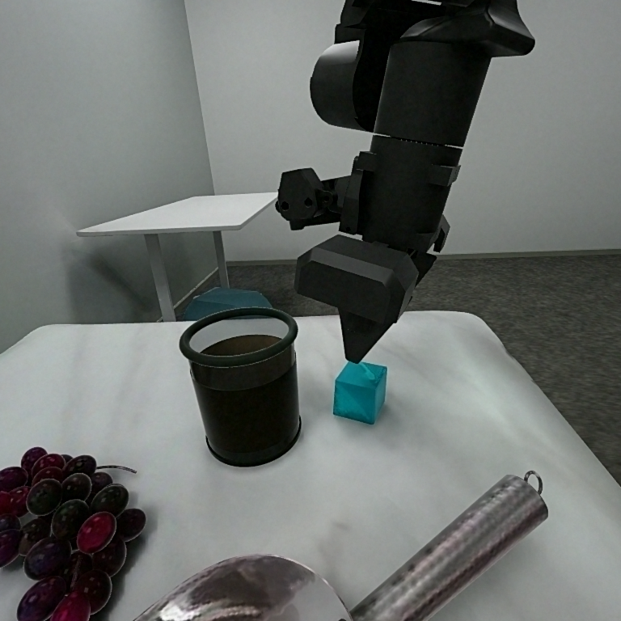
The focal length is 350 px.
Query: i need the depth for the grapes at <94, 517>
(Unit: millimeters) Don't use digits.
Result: one hundred ninety-eight millimetres
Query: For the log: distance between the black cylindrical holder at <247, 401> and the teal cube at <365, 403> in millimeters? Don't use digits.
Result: one hundred eight millimetres
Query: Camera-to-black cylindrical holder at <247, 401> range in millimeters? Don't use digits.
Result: two hundred forty-eight millimetres
